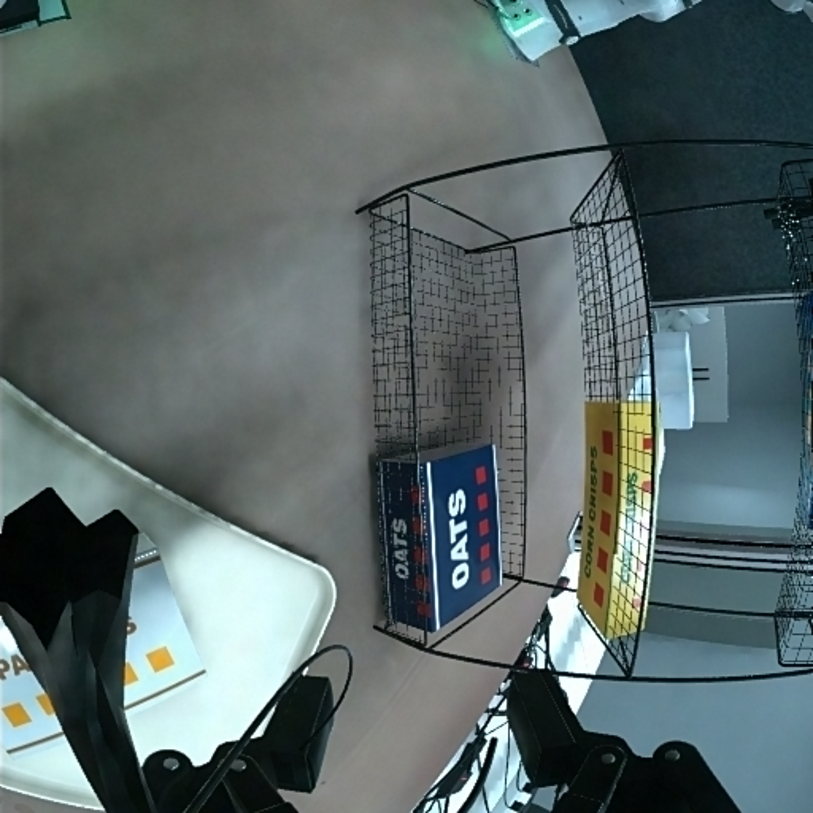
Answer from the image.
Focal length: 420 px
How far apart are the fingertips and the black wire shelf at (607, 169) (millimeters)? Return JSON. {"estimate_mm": 345}
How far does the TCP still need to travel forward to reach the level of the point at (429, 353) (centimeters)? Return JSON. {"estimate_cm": 27.5}
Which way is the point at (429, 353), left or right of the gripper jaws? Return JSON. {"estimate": "right"}
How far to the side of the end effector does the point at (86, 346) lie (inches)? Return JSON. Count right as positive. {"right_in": -7.7}
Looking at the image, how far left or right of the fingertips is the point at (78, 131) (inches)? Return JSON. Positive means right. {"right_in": -8.6}
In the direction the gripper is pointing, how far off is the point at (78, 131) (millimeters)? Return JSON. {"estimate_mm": 12}
